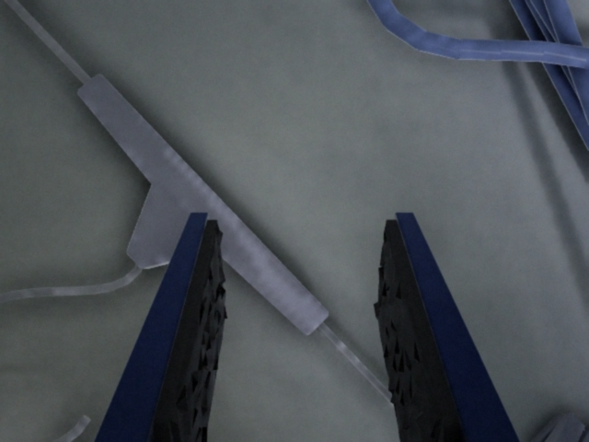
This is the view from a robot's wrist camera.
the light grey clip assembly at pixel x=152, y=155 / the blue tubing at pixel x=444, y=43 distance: 3.4 in
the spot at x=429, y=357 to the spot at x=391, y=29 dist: 3.9 in
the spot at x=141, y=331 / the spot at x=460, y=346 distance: 1.8 in
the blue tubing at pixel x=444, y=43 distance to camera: 5.7 in
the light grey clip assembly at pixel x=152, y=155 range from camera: 6.1 in
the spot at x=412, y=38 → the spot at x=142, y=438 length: 4.7 in
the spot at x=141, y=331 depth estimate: 3.2 in
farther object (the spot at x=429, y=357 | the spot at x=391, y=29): The spot at x=391, y=29
